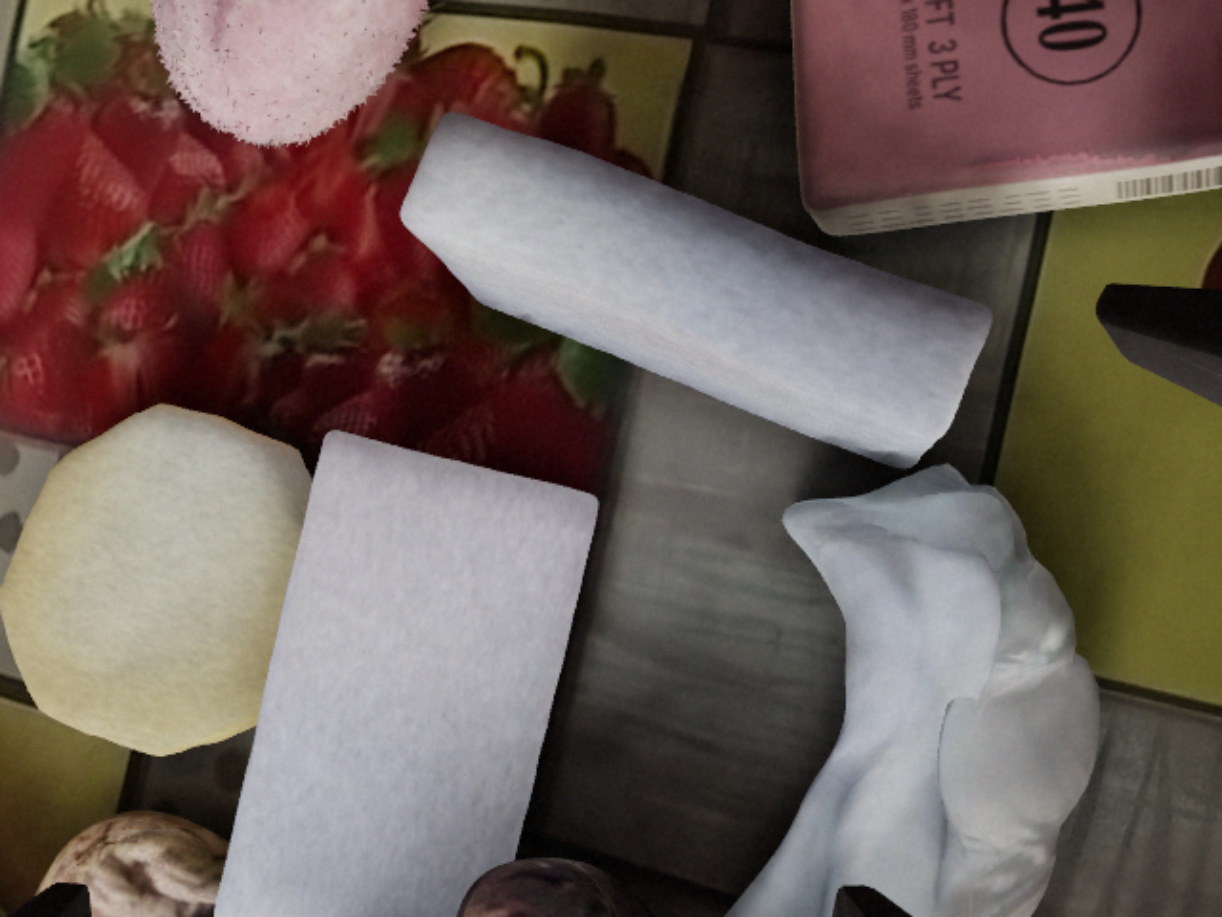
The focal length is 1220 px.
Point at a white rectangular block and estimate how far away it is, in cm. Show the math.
Location: (400, 767)
Endpoints: (269, 671), (544, 736)
Span in pixels = sqrt((544 - 269)^2 + (736 - 671)^2) = 283 px
Actual span: about 5.0 cm
Distance = focal length * actual span / span in pixels = 1220 * 5.0 / 283 = 21.6 cm
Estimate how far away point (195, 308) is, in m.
0.26
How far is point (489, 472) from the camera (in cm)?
21.7
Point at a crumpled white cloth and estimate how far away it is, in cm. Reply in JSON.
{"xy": [974, 717], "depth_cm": 18.5}
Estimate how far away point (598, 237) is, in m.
0.18
